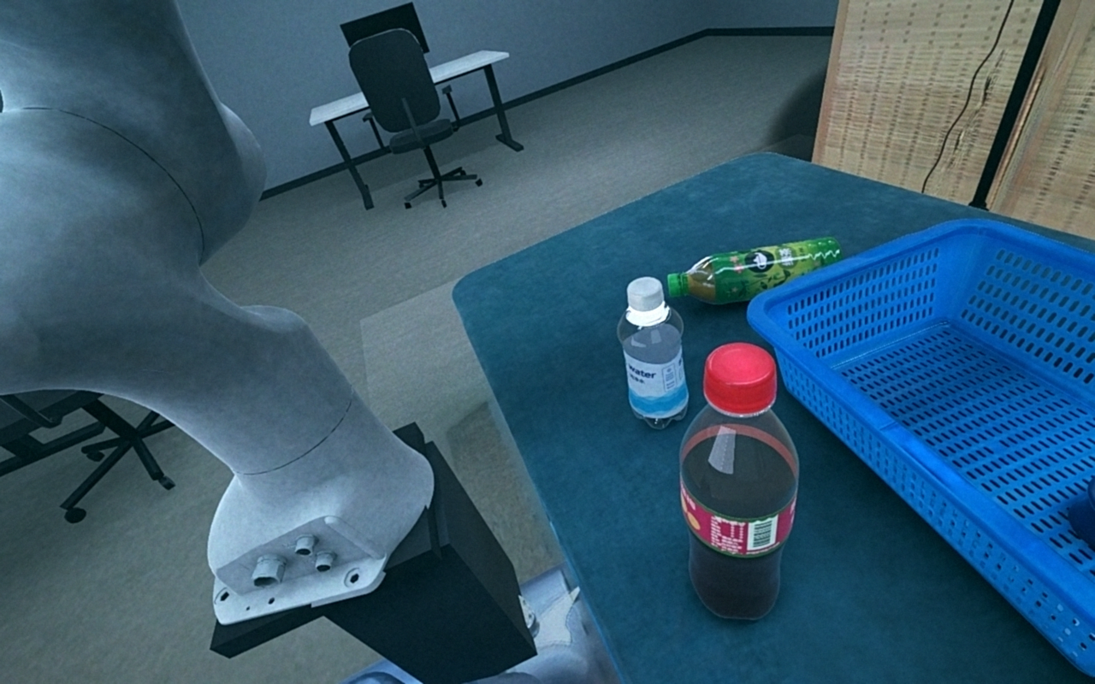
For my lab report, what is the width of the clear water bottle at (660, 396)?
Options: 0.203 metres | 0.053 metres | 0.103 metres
0.053 metres
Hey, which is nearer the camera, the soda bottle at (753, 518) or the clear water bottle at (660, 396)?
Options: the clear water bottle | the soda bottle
the soda bottle
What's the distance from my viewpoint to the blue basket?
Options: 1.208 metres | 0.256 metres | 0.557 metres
0.256 metres
